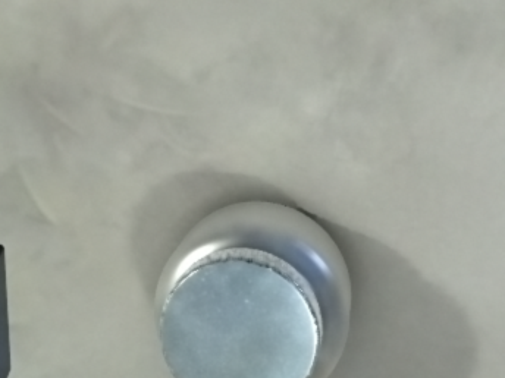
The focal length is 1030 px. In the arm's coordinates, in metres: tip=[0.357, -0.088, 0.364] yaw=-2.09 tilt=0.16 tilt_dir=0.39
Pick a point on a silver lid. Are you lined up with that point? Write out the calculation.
Silver lid: pixel (253, 325)
Spot straight below the gripper: (349, 65)
Gap right in the image ~ -0.034 m
Gap up in the image ~ -0.094 m
Image right, in the arm's axes = (cos(yaw), sin(yaw)) = (cos(-2.09), sin(-2.09)) = (-0.496, -0.868)
Image up, in the arm's axes = (-sin(yaw), cos(yaw)) = (0.868, -0.496)
Move = gap right * image right + gap up * image up = -0.034 * (-0.496, -0.868) + (-0.094) * (0.868, -0.496) = (-0.065, 0.076) m
New position = tip + move = (0.357, -0.088) + (-0.065, 0.076) = (0.292, -0.012) m
Length of the move = sqrt((-0.065)**2 + 0.076**2) = 0.100 m
Lined up (within 0.02 m)? 0.100 >= 0.02, so no
